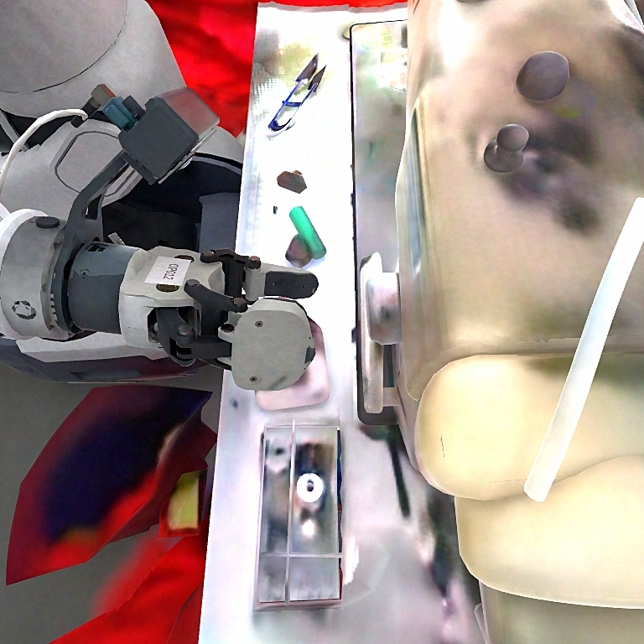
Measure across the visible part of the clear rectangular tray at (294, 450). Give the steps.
Physical size: about 6.1 cm
Edges: (261, 511), (337, 515)
Size in the image = sqrt((337 - 261)^2 + (515 - 511)^2) = 76 px
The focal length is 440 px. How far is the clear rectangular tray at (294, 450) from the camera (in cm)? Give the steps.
Depth = focal length * physical size / size in the image = 440 * 6.1 / 76 = 35.3 cm
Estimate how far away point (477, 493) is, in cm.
14.7
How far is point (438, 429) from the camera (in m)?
0.149
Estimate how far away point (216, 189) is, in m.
1.064
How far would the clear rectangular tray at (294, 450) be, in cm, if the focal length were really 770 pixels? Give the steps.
Depth = focal length * physical size / size in the image = 770 * 6.1 / 76 = 61.8 cm
